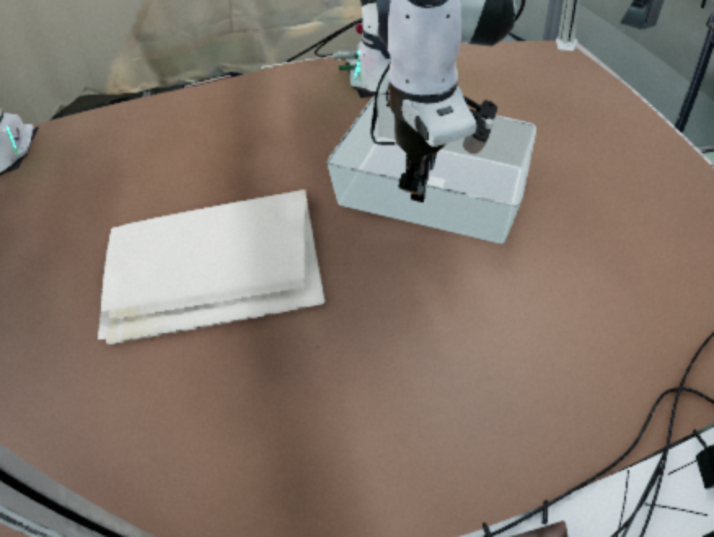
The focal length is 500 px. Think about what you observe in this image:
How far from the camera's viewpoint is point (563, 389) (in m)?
0.625

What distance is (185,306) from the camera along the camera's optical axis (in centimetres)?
73.7

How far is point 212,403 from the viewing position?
64.6cm

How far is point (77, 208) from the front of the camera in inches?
36.59

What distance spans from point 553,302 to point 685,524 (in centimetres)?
38.7

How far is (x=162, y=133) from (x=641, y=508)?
1176mm

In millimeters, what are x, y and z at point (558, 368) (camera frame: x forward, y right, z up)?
(647, 278, -143)

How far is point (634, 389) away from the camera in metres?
0.610

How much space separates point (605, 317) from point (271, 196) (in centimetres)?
60.3

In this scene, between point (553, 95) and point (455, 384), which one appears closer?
point (455, 384)

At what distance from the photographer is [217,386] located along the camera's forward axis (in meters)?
0.664

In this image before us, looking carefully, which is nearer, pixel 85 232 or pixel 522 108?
pixel 85 232

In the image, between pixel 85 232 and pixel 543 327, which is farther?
pixel 85 232

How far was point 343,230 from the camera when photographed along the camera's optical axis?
845mm

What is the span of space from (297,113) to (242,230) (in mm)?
405

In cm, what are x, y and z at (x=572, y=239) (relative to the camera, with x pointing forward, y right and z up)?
(80.3, 37.3, 4.7)

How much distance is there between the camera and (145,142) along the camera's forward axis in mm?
1065
